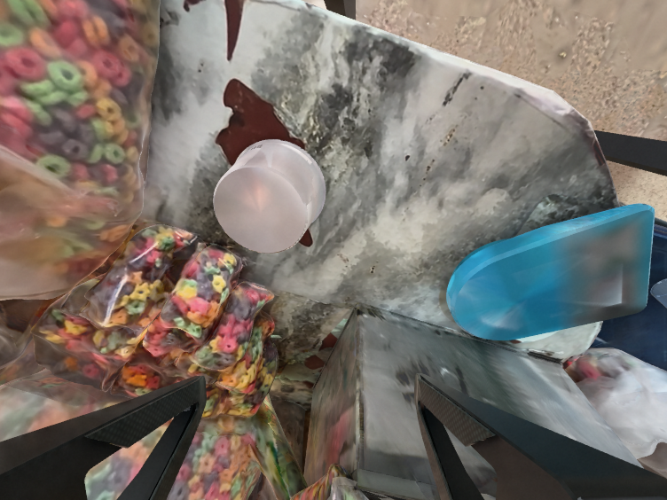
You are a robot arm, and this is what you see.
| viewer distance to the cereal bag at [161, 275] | 12.3 inches |
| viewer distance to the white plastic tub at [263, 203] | 9.5 inches |
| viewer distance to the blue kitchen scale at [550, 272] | 11.5 inches |
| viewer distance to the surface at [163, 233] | 12.7 inches |
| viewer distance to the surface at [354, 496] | 8.1 inches |
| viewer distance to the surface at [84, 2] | 7.2 inches |
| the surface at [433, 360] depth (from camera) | 13.3 inches |
